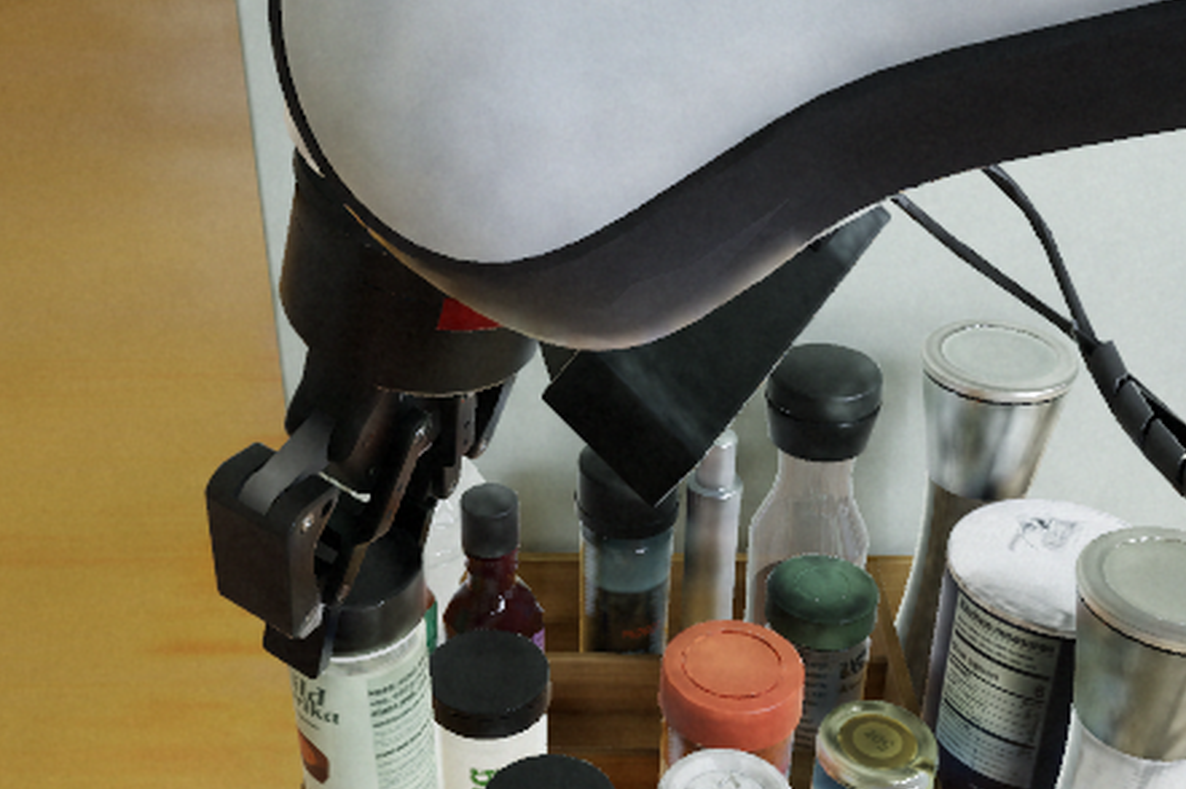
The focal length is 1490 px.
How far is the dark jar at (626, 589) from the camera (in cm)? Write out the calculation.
Actual span ≈ 4.1 cm
Edge pixels: (579, 588), (667, 591)
Apparent span = √((667 − 579)² + (591 − 588)²) = 88 px
Depth = focal length × actual span ÷ apparent span = 1490 × 4.1 ÷ 88 = 69.4 cm
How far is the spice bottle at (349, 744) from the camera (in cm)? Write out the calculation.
Actual span ≈ 4.5 cm
Edge pixels: (300, 751), (434, 732)
Apparent span = √((434 − 300)² + (751 − 732)²) = 135 px
Depth = focal length × actual span ÷ apparent span = 1490 × 4.5 ÷ 135 = 49.7 cm
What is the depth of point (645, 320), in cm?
20.9
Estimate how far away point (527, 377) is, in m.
0.717
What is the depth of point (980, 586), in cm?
57.9
